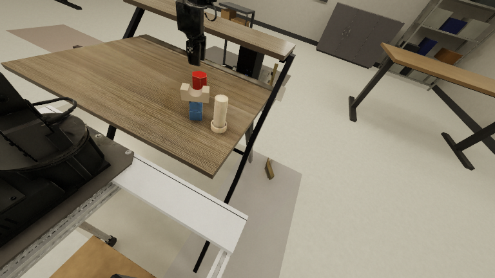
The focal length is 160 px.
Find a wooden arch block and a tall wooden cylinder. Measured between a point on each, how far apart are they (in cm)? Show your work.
Wooden arch block: at (198, 97), depth ≈ 37.2 cm
Tall wooden cylinder: at (219, 104), depth ≈ 35.0 cm
Gap across the image ≈ 5.5 cm
Depth gap = 37.2 − 35.0 = 2.2 cm
Distance = √(gap across the image² + depth gap²) = √(5.5² + 2.2²) = 5.9 cm
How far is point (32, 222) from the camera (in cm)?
21.5
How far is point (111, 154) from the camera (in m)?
0.308
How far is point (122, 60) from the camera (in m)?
0.544
